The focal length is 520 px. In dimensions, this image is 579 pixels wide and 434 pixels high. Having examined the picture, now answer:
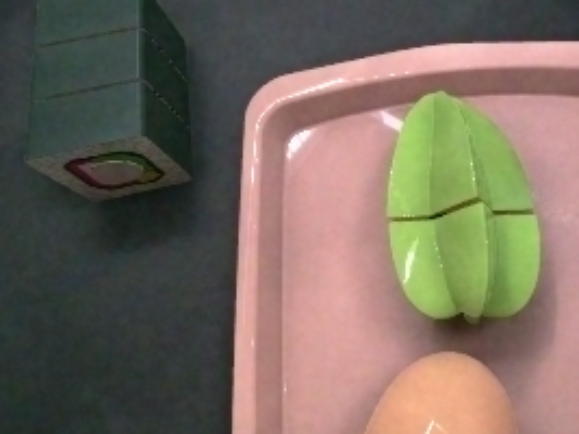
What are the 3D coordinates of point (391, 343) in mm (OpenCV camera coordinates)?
(35, 41, 172)

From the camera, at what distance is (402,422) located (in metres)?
0.129

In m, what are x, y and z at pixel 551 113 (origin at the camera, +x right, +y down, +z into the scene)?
(0.101, -0.040, 0.180)

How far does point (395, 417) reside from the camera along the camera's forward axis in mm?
131

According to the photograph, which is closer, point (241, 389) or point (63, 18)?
point (241, 389)

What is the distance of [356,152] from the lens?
0.649ft

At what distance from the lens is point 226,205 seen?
208 mm

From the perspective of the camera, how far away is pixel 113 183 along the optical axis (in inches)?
8.27

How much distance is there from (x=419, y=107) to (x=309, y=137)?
0.052m

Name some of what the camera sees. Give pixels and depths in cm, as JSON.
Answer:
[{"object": "dark green block", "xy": [120, 135], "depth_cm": 18.4}, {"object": "green vegetable", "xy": [445, 181], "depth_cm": 14.7}]

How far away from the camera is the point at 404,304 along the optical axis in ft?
0.574

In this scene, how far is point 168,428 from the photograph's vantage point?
0.188 m

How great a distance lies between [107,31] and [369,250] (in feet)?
0.388

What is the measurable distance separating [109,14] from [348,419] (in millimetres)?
160

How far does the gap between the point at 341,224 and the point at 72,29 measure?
0.115 meters

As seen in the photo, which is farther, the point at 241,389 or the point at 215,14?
the point at 215,14

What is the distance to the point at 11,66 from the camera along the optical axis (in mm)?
257
